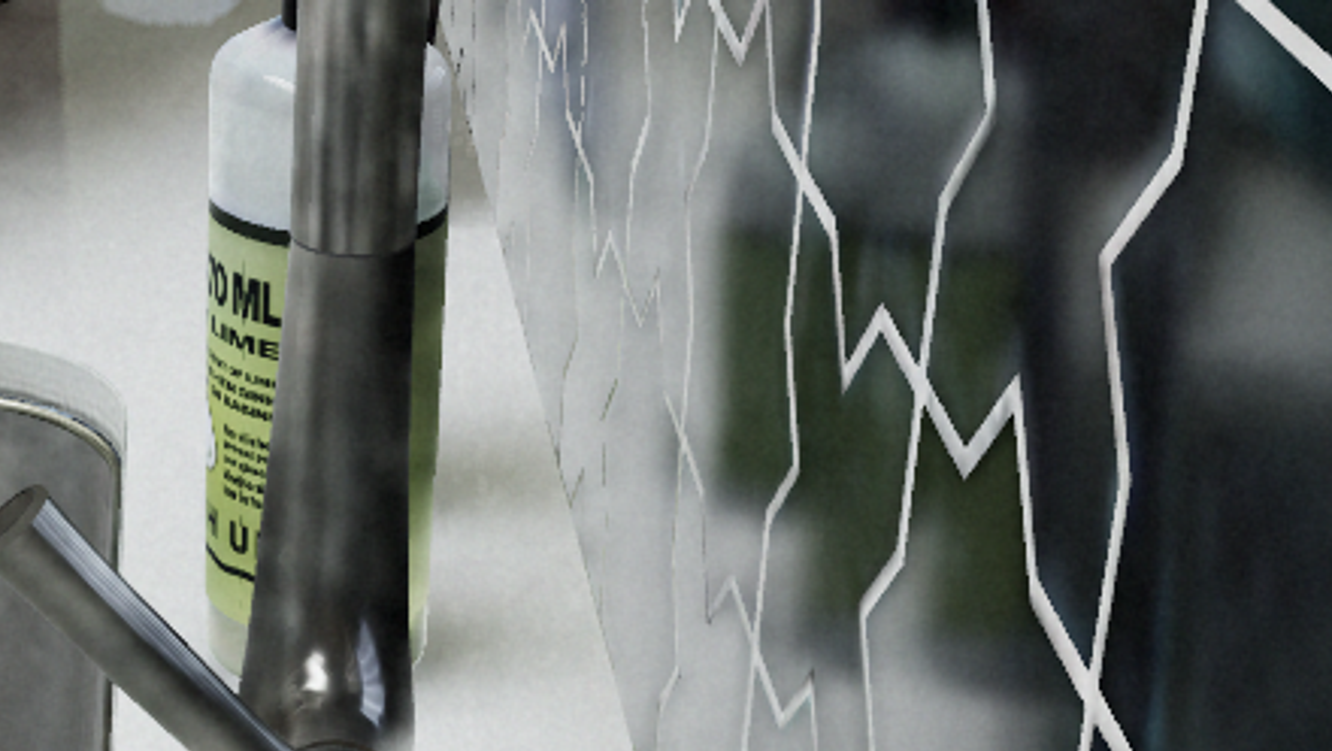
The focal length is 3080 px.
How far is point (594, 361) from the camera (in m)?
0.895
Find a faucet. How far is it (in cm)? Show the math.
Position in the image: (319, 582)
Edge pixels: (261, 513), (407, 513)
Size in the image = 407 - 261 = 146 px
Actual size ≈ 3.3 cm
Depth = focal length × actual size / size in the image = 3080 × 3.3 / 146 = 69.6 cm
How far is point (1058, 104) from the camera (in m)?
0.429
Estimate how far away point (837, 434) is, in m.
0.570
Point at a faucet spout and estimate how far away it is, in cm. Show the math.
Position in the image: (355, 183)
Edge pixels: (293, 125), (420, 130)
Size in the image = √((420 - 293)² + (130 - 125)²) = 127 px
Actual size ≈ 2.7 cm
Depth = focal length × actual size / size in the image = 3080 × 2.7 / 127 = 65.5 cm
